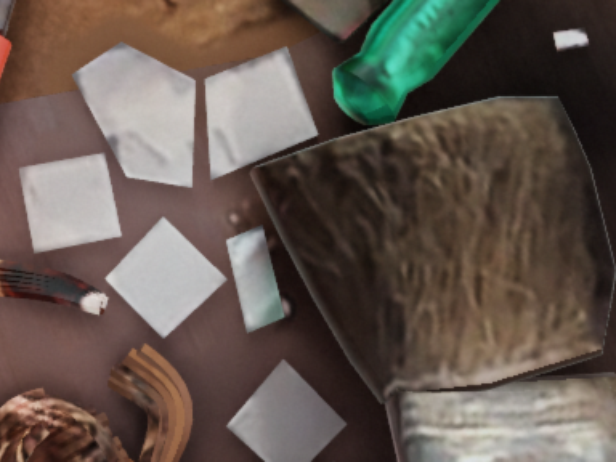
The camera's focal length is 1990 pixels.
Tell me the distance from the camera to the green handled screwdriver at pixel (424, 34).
Approx. 43.8 cm

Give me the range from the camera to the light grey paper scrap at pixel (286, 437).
Approx. 43.5 cm

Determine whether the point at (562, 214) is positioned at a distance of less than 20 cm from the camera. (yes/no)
No

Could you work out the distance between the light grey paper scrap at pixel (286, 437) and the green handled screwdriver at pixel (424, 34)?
Approx. 9.4 cm

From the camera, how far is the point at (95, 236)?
Approx. 43.7 cm

